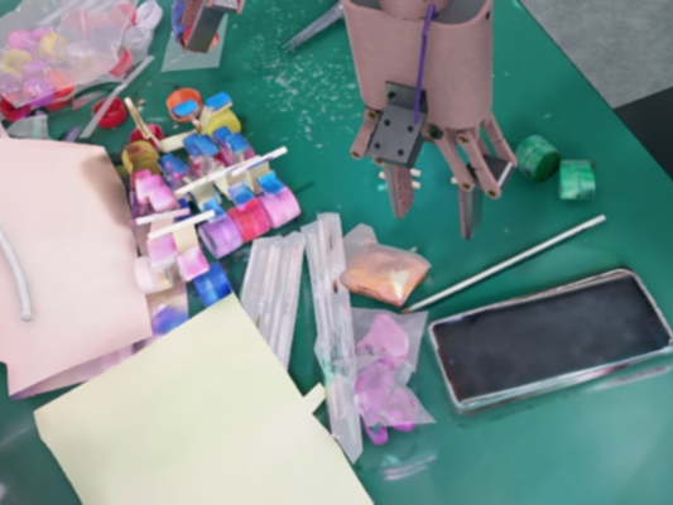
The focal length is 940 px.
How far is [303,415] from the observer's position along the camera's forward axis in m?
0.68

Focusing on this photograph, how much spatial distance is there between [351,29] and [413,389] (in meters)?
0.27

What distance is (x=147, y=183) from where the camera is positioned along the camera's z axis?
79.0cm

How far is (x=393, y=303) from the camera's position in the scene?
723mm

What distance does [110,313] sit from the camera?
0.76m

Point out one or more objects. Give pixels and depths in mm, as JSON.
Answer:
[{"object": "purple clay", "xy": [375, 407], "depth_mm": 660}, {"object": "black phone", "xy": [621, 313], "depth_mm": 695}, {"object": "orange packet", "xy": [357, 274], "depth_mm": 734}]

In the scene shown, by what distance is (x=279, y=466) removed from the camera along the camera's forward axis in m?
0.66

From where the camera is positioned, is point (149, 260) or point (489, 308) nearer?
point (489, 308)

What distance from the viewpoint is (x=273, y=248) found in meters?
0.79

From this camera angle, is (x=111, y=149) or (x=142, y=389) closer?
(x=142, y=389)

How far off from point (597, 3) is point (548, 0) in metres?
0.11

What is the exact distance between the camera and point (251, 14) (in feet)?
3.31

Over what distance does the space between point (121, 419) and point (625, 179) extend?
0.45 meters

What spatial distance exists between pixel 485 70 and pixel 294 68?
41.3 centimetres

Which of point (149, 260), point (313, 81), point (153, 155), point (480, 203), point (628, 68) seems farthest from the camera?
point (628, 68)

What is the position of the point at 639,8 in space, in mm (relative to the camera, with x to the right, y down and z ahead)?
(658, -530, 2065)

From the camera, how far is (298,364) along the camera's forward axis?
72.0cm

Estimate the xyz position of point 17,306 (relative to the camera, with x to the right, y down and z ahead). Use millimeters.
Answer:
(-258, 43, 757)
